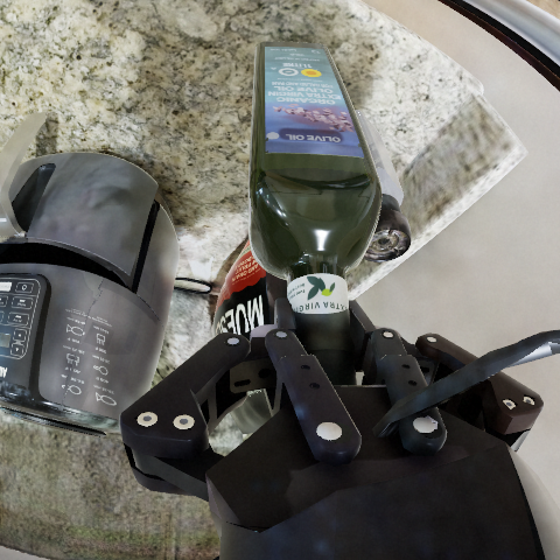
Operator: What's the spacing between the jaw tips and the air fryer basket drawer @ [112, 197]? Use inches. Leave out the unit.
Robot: 10.3
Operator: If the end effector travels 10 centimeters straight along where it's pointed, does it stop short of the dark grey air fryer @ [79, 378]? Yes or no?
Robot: no
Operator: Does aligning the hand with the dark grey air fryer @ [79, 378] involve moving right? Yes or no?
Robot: no
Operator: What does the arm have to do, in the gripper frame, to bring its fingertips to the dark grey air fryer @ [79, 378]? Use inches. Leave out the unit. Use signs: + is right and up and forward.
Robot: [-8.0, -4.4, 3.1]
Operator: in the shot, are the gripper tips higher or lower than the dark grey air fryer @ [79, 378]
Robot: higher
